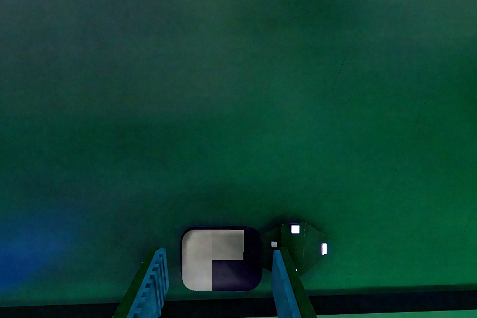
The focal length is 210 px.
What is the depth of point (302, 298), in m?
0.080
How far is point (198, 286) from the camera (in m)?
0.116
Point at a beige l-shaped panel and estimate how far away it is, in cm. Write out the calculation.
Position in the image: (213, 267)
Edges: (180, 259), (325, 254)
Size in pixels = √((325 - 180)² + (259 - 254)²) = 145 px
True size ≈ 7.7 cm
Depth = focal length × true size / size in pixels = 210 × 7.7 / 145 = 11.2 cm
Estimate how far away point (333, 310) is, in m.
0.109
